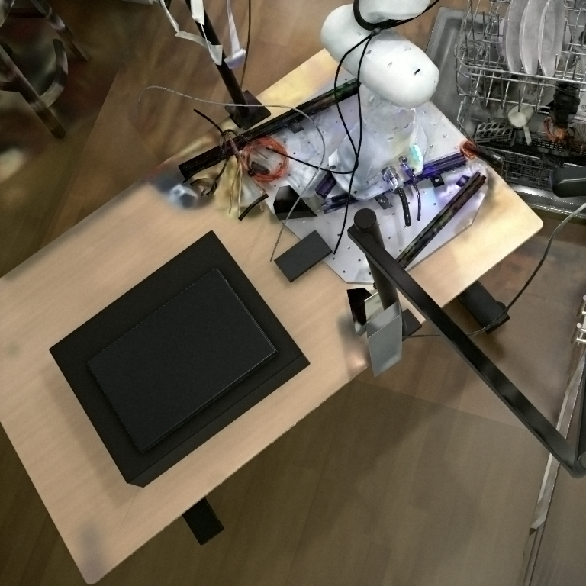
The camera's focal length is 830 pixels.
How far back from the lens is the black slab at (143, 370), in feet?
5.7 feet
how far apart the black slab at (143, 370) and pixel (333, 514)
Report lengths in feet.
3.0 feet
How far does the camera sit from pixel (583, 226), in feet?
8.2 feet
Give me the direct distance from pixel (578, 127) to pixel (515, 8). Report lengths in feet.
1.4 feet
